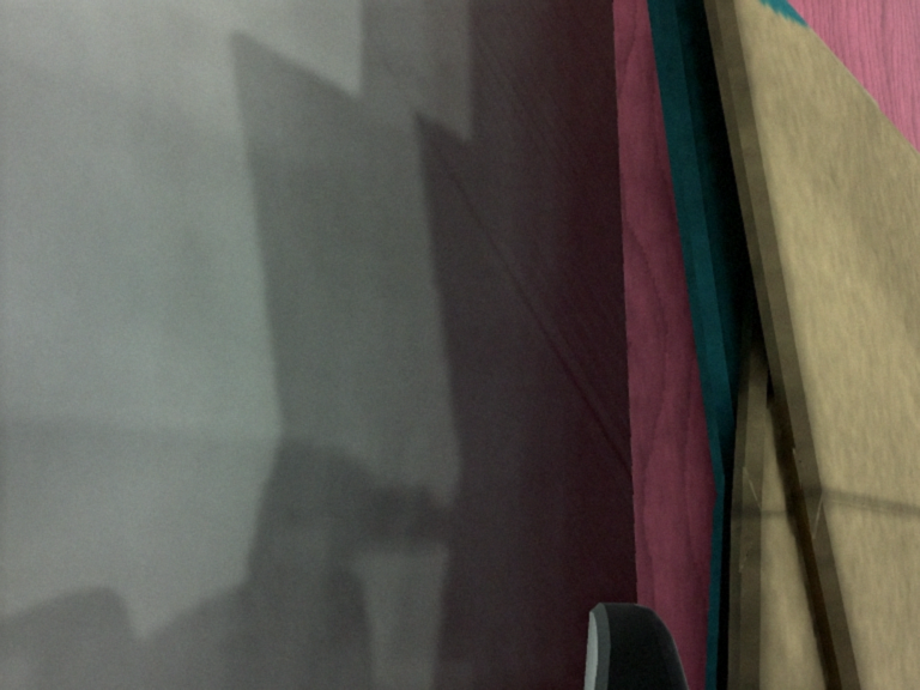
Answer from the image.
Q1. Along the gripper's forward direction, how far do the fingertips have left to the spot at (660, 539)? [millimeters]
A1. Around 47 millimeters forward.

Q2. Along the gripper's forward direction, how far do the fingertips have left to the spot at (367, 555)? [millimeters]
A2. Around 75 millimeters forward.

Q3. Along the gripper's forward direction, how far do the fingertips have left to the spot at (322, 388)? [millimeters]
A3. Around 81 millimeters forward.

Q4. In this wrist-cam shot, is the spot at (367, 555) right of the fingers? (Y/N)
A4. N

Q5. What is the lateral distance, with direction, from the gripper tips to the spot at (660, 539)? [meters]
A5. Estimate: 0.012 meters left.

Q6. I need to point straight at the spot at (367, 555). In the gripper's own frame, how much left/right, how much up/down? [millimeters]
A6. It's 59 millimeters left and 27 millimeters down.

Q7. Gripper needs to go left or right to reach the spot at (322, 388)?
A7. Left, no doubt.

